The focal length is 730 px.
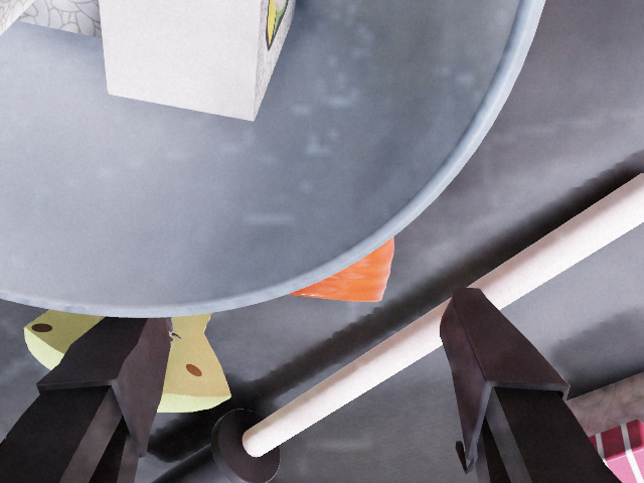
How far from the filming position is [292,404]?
202 mm

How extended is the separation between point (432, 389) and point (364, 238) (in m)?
0.119

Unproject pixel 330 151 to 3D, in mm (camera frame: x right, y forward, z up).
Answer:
(1, 119, 15)

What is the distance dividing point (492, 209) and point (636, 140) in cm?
3.3

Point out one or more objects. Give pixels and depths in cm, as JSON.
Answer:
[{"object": "dark handled utensil", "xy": [255, 443], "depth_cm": 20.9}]

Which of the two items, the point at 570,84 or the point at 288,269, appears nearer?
the point at 288,269

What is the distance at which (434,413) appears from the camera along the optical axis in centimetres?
21.4

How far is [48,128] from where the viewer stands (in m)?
0.136

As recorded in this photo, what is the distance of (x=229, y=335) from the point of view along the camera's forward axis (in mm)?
202

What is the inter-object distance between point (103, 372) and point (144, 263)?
0.020m

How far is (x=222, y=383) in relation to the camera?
0.170 meters

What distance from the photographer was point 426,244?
6.66 inches

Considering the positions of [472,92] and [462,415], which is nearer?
[472,92]

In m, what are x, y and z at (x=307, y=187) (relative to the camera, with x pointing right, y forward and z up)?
(-0.002, 0.118, 0.009)

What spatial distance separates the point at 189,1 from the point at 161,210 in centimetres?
4.5

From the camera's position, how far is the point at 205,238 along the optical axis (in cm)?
12.3

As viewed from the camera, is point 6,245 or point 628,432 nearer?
point 6,245

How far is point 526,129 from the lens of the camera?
0.475 ft
